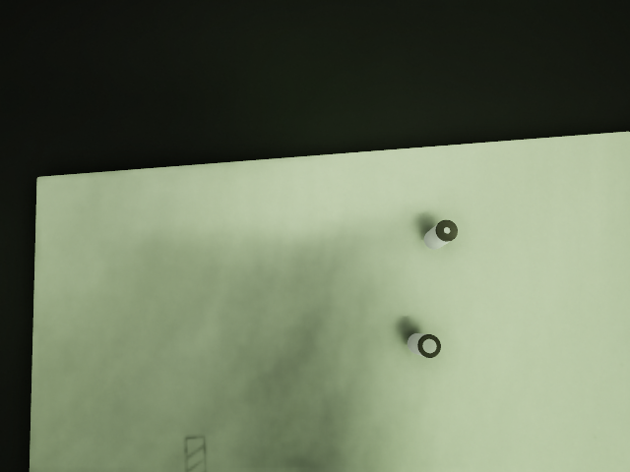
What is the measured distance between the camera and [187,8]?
209 millimetres

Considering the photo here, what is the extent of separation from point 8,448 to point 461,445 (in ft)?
0.54

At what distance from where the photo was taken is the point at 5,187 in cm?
19.5

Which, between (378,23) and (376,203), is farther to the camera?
(378,23)

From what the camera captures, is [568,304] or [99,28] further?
[99,28]

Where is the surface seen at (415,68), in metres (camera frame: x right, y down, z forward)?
(0.043, -0.072, 0.204)

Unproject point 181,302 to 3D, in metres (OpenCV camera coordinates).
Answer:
(-0.050, 0.025, 0.180)

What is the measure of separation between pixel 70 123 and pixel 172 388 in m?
0.12

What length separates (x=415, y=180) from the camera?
0.19m

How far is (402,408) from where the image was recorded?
17.3 centimetres

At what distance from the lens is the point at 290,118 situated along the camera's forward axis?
20.0 cm

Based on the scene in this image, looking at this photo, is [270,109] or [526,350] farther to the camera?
[270,109]

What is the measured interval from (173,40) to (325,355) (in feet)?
0.48

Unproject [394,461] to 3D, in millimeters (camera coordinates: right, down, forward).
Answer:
(28, 80, 169)

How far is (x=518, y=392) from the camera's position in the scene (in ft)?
0.57

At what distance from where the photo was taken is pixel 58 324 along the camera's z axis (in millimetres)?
178

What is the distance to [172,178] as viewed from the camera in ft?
0.62

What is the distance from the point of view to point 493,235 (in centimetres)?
18.4

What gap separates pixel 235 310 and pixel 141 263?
4.1cm

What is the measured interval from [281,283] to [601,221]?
0.13 m

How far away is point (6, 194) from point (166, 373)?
0.328ft
